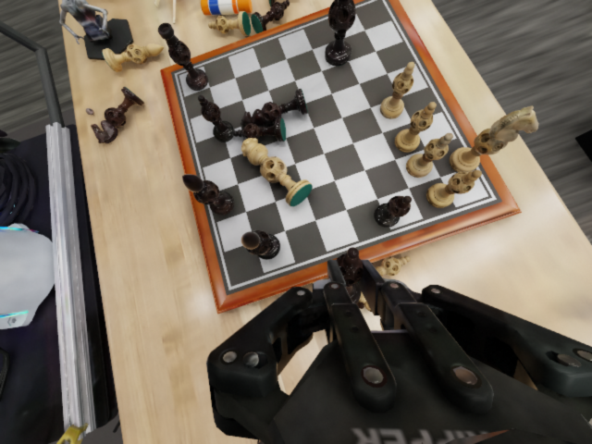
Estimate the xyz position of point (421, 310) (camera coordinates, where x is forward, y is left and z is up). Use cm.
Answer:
(9.0, -5.1, -3.6)

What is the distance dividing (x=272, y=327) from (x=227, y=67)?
0.370 m

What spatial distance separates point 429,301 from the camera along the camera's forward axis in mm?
109

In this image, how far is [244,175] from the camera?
29.0 centimetres

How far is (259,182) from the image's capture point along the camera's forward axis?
0.940 ft

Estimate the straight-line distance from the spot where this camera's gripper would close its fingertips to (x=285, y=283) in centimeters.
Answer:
11.6

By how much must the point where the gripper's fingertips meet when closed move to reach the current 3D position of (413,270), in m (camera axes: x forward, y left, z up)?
(0.103, -0.103, -0.022)

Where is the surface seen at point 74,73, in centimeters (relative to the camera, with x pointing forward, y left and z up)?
(37.9, 37.9, 25.4)

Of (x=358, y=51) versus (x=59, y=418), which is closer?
(x=358, y=51)

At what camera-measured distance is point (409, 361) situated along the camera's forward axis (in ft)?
0.243

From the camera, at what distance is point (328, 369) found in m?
0.072

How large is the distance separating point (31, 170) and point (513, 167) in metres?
0.848

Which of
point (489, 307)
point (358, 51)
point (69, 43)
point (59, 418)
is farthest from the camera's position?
point (69, 43)

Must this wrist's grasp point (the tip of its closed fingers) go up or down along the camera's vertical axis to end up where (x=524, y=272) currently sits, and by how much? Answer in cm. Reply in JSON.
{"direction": "down", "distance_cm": 2.2}

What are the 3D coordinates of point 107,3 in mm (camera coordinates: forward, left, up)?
(405, 343, 399)

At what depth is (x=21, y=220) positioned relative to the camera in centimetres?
43.2

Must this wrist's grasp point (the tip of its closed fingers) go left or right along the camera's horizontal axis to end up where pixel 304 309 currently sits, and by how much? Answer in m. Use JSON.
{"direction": "left", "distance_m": 0.034}

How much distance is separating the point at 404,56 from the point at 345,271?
31.9cm

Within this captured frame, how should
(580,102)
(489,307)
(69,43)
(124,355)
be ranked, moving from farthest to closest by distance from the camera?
(580,102) → (69,43) → (124,355) → (489,307)

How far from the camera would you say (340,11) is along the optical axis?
251mm

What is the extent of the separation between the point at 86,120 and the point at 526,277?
2.139 ft

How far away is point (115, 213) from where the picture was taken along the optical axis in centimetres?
32.0

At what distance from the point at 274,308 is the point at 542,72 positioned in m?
2.066

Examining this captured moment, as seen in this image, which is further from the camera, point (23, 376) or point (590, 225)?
point (590, 225)

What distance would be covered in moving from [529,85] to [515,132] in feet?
5.657

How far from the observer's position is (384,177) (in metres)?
0.272
